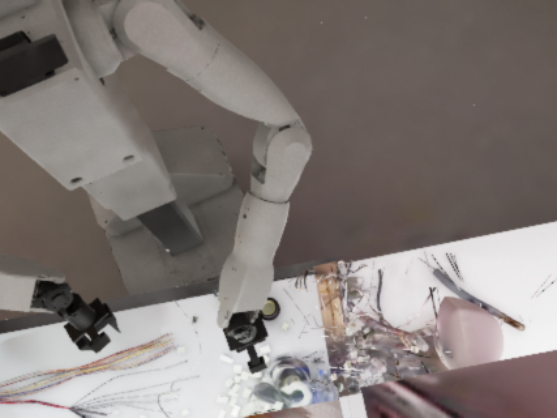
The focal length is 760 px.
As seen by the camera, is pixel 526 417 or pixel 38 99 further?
pixel 526 417

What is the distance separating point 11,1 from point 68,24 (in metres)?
0.097

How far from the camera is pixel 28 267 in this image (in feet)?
5.364

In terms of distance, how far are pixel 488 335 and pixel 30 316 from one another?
1205 millimetres

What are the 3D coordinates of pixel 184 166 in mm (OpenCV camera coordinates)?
(-313, -141, 2513)

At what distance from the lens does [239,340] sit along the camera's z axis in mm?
1811

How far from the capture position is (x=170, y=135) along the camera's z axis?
100.22 inches

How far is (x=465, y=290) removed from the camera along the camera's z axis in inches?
77.20

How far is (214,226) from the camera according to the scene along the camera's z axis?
2.643 m

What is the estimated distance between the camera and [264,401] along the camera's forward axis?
1893 millimetres

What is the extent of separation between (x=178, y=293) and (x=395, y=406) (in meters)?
0.731

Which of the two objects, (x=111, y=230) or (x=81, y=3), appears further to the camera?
(x=111, y=230)

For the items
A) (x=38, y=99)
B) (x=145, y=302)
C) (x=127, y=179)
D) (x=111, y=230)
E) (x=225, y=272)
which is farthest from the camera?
(x=111, y=230)

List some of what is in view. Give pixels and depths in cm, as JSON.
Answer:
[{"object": "clear bag", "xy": [294, 389], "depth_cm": 187.6}]

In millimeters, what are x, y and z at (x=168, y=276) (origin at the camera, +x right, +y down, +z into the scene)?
(-379, 232, 2608)

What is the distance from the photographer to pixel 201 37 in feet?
4.604

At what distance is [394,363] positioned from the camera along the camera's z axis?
1.627m

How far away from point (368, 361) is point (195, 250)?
3.443 ft
